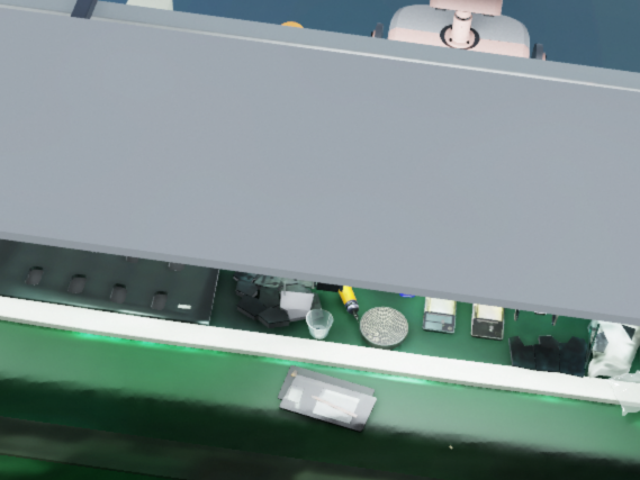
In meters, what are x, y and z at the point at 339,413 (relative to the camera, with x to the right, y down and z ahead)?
(0.043, 0.390, 2.942)

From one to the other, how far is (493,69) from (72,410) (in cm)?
120.0

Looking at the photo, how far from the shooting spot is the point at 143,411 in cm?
293.4

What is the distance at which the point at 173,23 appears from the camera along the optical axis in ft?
8.594

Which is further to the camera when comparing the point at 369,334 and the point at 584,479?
the point at 369,334

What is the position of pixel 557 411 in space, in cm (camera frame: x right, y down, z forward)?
(54.4, 39.4, 297.8)

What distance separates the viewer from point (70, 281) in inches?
123.49

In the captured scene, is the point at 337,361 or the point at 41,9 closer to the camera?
the point at 41,9

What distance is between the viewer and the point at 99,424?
2909mm

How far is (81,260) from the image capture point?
317.7 centimetres

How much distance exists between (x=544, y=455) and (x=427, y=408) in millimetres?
282

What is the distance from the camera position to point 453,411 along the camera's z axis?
2.967 meters

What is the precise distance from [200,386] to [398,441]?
1.534 ft

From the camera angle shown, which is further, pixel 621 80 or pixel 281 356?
pixel 281 356

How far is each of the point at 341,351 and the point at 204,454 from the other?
41.3 centimetres

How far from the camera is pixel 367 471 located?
111.77 inches

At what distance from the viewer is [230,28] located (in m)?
2.616
